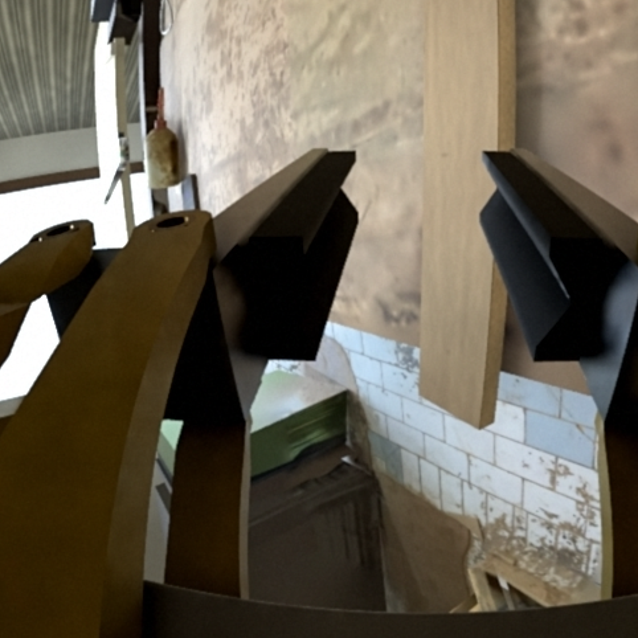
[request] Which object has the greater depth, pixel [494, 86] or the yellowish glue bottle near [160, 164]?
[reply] yellowish glue bottle near [160, 164]
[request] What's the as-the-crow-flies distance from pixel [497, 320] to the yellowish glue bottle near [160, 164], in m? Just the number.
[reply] 0.699
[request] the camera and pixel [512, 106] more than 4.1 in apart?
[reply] yes
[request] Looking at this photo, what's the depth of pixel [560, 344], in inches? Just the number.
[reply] 2.5
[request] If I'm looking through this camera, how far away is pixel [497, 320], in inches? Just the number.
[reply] 9.8
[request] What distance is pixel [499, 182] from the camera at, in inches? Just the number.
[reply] 3.6
